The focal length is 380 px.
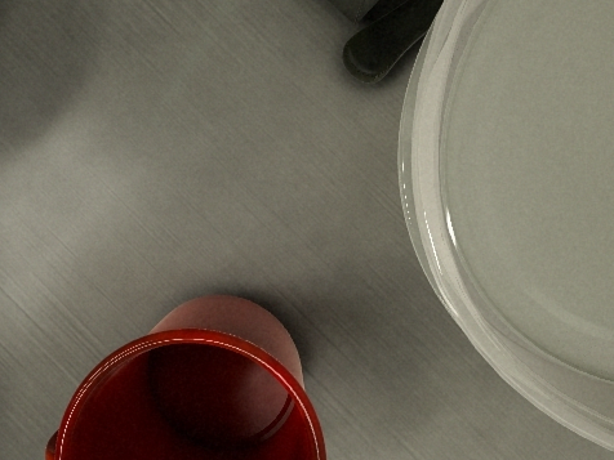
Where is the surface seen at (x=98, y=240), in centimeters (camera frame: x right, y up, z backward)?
(-11.2, -0.5, -19.7)

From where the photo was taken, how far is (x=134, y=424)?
0.557 feet

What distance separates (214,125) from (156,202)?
0.05 meters

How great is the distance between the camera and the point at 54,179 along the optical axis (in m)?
0.20

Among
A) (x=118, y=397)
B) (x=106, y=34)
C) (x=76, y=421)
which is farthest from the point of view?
(x=106, y=34)

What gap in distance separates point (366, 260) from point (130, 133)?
0.464ft

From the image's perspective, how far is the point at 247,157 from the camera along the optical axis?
7.80 inches

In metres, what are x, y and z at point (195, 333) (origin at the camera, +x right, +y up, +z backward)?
(-0.037, -0.033, -0.122)

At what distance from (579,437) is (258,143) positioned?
0.22 m

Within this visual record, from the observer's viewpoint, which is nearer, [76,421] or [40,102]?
[76,421]

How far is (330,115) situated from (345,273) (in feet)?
0.27

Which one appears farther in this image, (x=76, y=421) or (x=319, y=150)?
(x=319, y=150)

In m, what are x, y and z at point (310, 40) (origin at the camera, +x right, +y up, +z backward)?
(0.001, 0.099, -0.197)

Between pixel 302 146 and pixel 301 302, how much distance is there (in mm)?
81

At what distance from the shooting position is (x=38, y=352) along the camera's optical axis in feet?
0.65

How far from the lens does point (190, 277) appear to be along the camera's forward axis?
7.84 inches

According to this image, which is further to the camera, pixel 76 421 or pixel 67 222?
pixel 67 222

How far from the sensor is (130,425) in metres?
0.17

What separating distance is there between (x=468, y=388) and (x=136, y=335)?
0.575 feet

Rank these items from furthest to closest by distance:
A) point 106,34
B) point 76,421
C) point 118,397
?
point 106,34
point 118,397
point 76,421

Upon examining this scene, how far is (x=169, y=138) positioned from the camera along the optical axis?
0.20 m

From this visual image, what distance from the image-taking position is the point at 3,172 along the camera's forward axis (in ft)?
0.64

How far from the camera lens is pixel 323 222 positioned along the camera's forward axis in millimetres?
200
